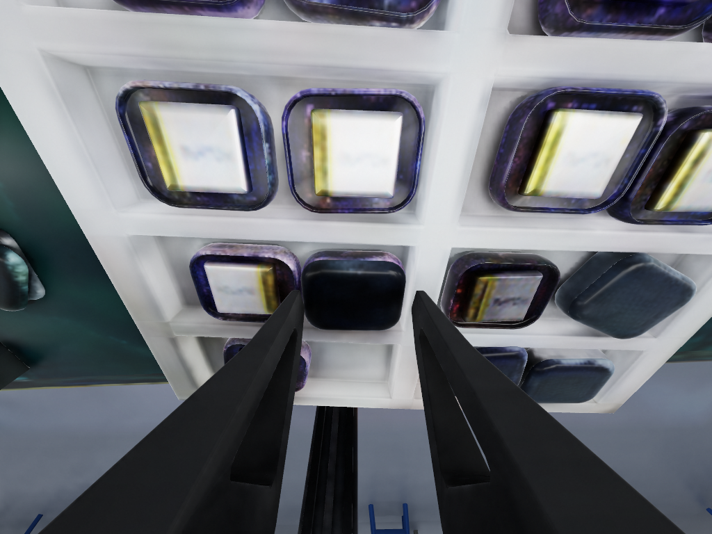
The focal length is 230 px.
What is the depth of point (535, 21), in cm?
7.1
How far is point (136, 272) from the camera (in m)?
0.101
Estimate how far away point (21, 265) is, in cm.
11.8
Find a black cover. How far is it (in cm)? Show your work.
Location: (342, 285)
Opposite edges: (302, 294), (403, 296)
Apparent size = sqrt((403 - 302)^2 + (296 - 294)^2) = 101 px
Physical size ≈ 4.5 cm
Depth = focal length * physical size / apparent size = 230 * 4.5 / 101 = 10.2 cm
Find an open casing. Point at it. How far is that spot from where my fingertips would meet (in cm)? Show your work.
Where the fingertips would meet: pixel (358, 299), depth ≈ 10.2 cm
Open casing: pixel (364, 170), depth ≈ 8.0 cm
Forward = object depth - fingertip depth = 8.0 - 10.2 = -2.2 cm
Right of the fingertips ≈ 0.2 cm
Down from the fingertips ≈ -4.7 cm
Distance = sqrt(forward^2 + right^2 + down^2) = sqrt((-2.2)^2 + 0.2^2 + (-4.7)^2) = 5.2 cm
